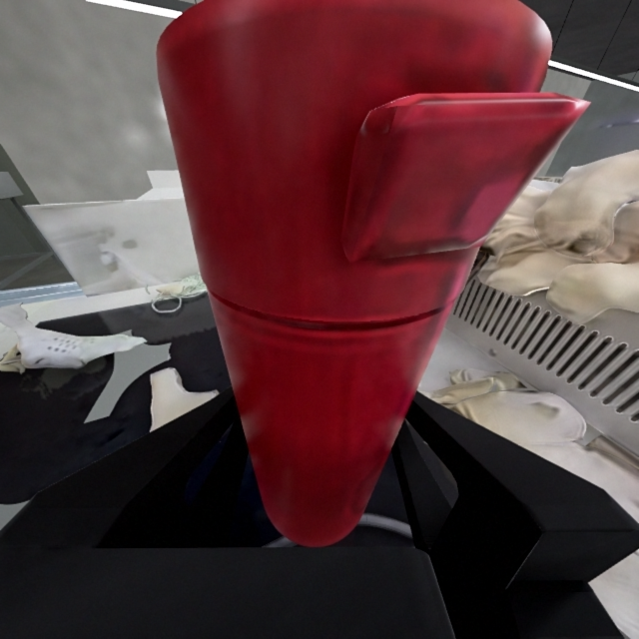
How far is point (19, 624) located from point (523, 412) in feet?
0.869

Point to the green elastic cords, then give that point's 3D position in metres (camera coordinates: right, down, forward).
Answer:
(188, 287), at (-0.248, -0.061, 0.416)

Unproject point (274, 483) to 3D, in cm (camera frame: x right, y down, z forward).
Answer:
(-1.6, 5.7, 7.6)

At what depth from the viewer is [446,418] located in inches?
2.59

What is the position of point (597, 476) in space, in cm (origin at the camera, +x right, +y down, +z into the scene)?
(19.1, 10.8, 15.2)

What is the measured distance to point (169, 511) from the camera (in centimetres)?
4.9

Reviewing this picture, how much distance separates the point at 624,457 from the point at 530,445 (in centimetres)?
7.4

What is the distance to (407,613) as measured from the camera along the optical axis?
2.8 centimetres

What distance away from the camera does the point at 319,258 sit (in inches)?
1.17

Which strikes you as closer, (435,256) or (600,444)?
(435,256)

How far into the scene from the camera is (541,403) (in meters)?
0.194

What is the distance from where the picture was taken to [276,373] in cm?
4.4

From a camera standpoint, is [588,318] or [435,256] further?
[588,318]

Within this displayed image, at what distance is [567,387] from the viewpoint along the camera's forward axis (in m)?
0.204

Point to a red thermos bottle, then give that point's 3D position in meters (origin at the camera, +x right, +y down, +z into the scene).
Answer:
(359, 156), at (0.004, -0.016, 0.022)

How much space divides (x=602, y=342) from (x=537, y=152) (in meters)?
0.259

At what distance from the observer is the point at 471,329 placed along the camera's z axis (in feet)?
0.901

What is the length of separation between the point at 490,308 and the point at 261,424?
0.929 ft

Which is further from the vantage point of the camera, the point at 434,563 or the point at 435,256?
the point at 434,563
